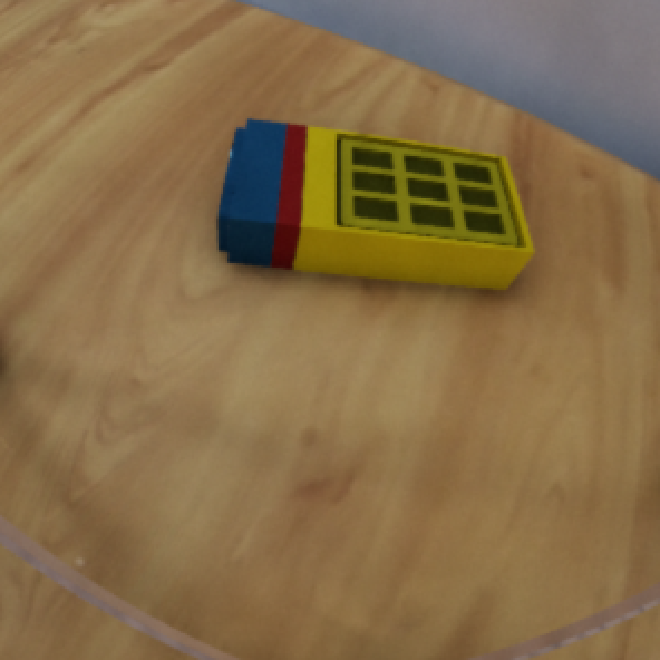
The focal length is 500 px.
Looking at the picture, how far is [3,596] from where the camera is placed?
5.65 inches

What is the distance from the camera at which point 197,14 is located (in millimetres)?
317

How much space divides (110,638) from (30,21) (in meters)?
0.401

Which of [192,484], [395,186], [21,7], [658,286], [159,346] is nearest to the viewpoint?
[192,484]

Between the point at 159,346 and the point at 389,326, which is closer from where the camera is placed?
the point at 159,346

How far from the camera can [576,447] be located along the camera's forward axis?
21.0cm

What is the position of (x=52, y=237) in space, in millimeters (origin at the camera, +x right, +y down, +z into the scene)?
(-133, -39, 213)

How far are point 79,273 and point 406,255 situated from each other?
148mm

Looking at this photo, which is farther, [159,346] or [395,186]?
[395,186]

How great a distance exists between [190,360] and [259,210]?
6.8 centimetres

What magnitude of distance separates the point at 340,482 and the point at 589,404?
12.5 centimetres

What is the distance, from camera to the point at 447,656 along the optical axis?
16.2cm

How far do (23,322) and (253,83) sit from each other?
0.200 meters

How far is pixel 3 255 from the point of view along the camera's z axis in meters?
0.204

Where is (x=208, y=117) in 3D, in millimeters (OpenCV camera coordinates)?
(-71, -121, 266)

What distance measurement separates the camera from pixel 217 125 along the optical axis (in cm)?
26.4

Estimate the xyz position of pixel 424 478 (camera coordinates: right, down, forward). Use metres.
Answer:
(0.037, 0.060, 0.195)

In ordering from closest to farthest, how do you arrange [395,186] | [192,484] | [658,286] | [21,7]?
[192,484]
[395,186]
[658,286]
[21,7]

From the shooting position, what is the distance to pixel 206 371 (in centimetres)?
20.0

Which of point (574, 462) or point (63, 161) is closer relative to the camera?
point (574, 462)

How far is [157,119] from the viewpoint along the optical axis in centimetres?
25.9

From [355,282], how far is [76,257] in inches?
5.14

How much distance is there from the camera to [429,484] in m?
0.194
